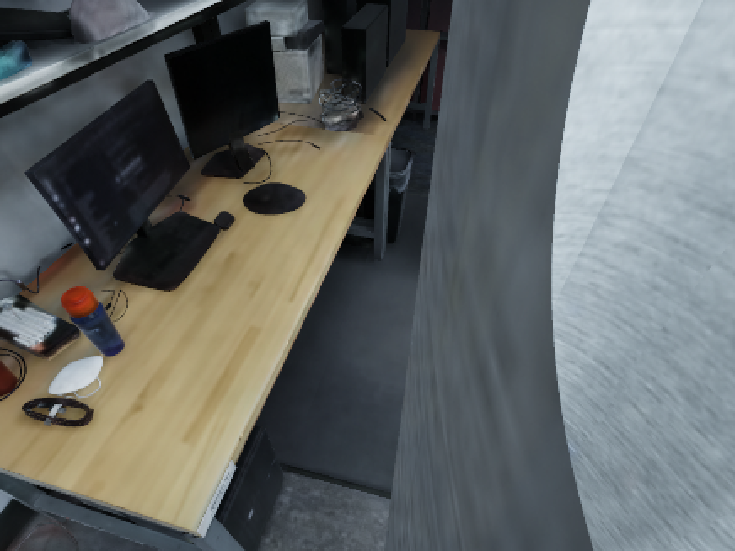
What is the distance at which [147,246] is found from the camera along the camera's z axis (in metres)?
1.46

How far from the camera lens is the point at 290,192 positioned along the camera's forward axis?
171.3cm

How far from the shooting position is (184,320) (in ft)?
4.03

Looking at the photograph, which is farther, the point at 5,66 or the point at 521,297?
the point at 5,66

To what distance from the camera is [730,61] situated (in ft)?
0.35

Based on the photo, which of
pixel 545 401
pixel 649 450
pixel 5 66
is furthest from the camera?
pixel 5 66

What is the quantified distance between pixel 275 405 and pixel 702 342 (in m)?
1.86

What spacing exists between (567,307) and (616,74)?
88mm

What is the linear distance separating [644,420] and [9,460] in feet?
4.14

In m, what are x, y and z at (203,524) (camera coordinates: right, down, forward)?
(-0.351, 0.536, 0.831)

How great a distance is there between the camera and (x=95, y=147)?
3.762ft

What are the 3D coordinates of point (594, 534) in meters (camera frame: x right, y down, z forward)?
(0.117, 0.136, 0.206)

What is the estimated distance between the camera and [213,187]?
176.5cm

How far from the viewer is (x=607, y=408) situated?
0.18 metres

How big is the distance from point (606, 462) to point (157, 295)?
1.36 m

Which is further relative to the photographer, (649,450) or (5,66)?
(5,66)

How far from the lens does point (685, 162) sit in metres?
0.12

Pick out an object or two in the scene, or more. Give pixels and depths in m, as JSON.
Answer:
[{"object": "monitor", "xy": [134, 132], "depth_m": 1.335}]
